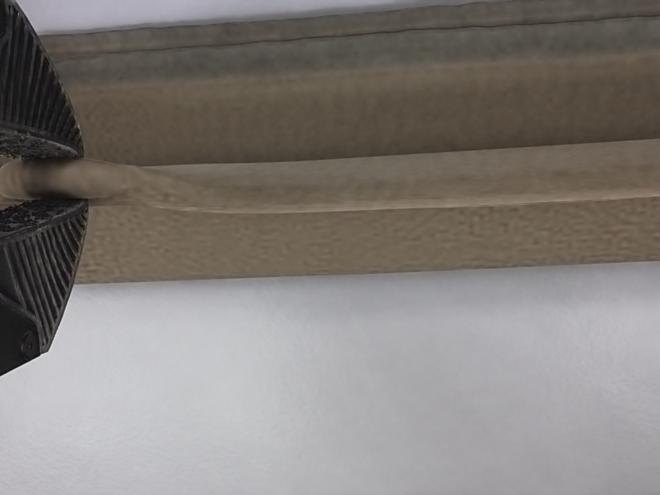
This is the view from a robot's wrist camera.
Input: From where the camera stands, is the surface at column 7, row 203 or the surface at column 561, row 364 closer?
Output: The surface at column 7, row 203.
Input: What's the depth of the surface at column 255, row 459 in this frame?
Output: 11.6 inches.
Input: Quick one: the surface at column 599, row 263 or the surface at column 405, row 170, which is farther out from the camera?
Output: The surface at column 599, row 263.
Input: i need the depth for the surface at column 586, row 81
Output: 9.3 inches.
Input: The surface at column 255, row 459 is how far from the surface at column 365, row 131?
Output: 5.3 inches.
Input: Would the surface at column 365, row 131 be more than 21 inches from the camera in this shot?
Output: No.
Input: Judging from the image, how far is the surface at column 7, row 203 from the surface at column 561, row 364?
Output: 7.4 inches.
